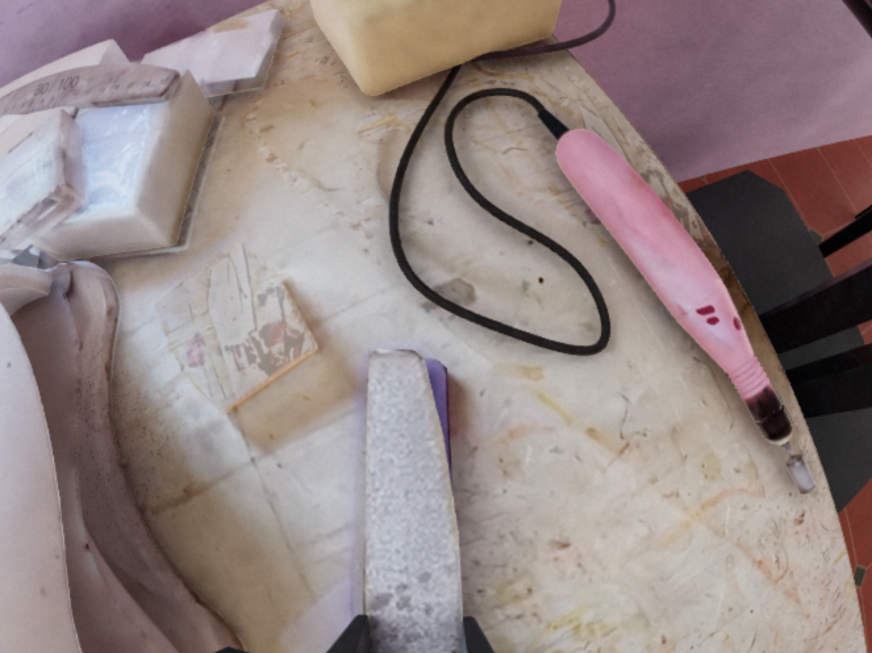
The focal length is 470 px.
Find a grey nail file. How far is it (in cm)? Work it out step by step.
Pixel: (408, 482)
Endpoints: (364, 545), (458, 545)
Span in pixels = 458 - 364 = 94 px
Real span ~ 2.6 cm
Distance = focal length * real span / span in pixels = 470 * 2.6 / 94 = 13.0 cm
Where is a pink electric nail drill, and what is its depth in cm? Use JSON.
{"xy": [614, 205], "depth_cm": 14.9}
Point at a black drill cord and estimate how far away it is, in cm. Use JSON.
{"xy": [529, 338], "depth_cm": 15.4}
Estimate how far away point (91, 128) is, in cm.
14.2
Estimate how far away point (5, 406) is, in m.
0.07
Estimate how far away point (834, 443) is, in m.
0.58
